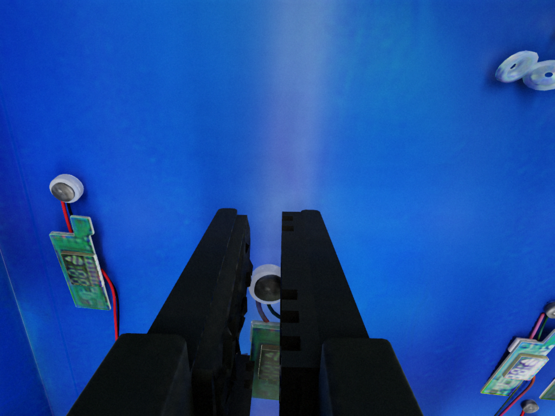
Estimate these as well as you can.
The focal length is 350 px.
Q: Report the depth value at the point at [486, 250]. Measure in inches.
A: 4.3 inches.
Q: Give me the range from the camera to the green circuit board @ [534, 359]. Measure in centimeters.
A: 12.7 centimeters.
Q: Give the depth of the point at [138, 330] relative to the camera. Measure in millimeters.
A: 131 millimeters.
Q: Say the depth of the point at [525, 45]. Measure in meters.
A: 0.082 meters.
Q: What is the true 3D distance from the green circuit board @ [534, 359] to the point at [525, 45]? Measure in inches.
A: 4.3 inches.
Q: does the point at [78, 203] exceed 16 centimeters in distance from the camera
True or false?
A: False.
